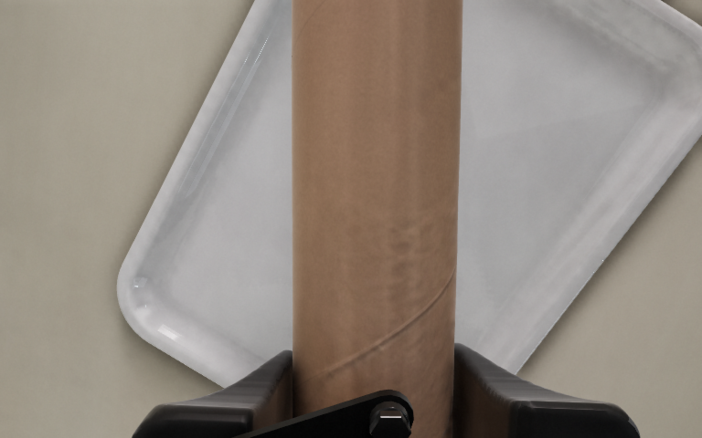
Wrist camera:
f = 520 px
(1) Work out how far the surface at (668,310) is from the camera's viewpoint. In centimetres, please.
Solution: approx. 25.4 cm
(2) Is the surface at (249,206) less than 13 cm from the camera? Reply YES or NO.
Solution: NO
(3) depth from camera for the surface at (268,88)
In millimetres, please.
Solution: approx. 249 mm
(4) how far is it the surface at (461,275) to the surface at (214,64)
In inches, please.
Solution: approx. 6.2 in
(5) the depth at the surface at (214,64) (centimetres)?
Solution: approx. 25.2 cm
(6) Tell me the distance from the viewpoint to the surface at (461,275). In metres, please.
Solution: approx. 0.259 m
